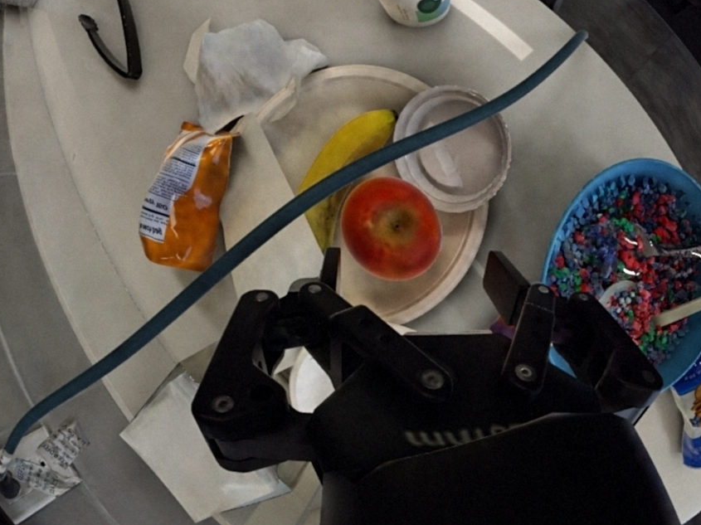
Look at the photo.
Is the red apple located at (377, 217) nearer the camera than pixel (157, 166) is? Yes.
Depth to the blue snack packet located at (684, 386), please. 17.2cm or so.
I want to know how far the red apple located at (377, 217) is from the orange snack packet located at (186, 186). Just about 16.9cm.
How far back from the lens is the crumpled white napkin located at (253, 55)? It's about 24.8cm away.
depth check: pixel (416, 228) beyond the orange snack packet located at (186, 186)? No.
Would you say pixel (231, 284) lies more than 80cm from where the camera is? No.
